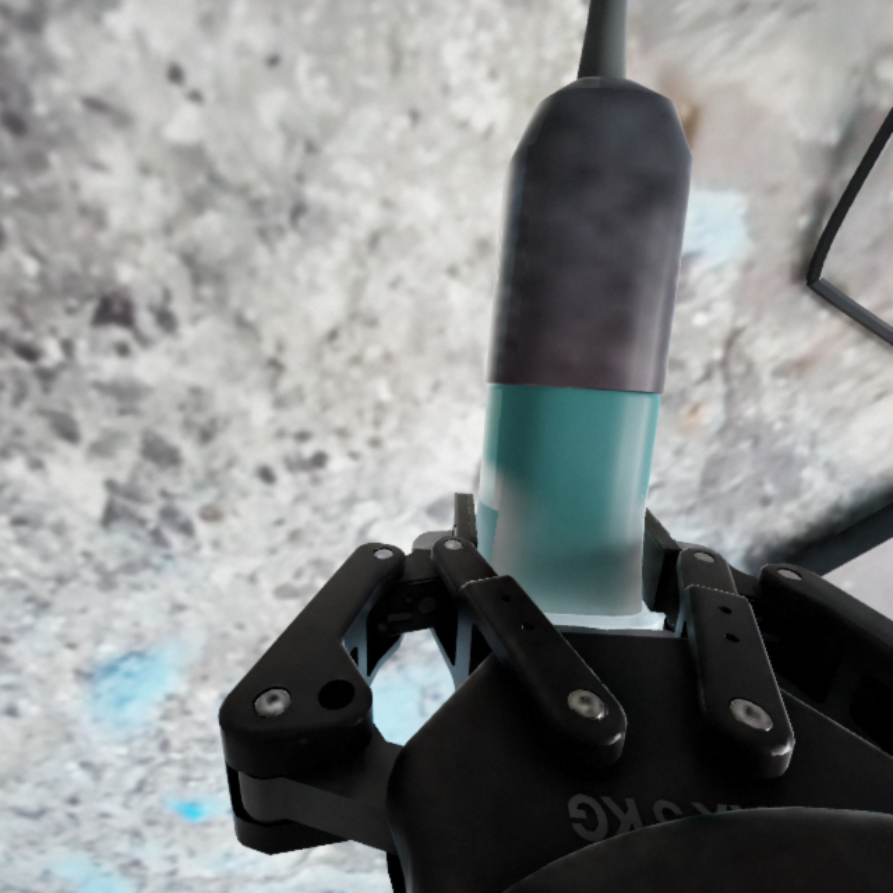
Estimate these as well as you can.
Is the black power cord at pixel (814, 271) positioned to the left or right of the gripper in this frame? right
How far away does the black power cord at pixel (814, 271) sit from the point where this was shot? 22.3 cm
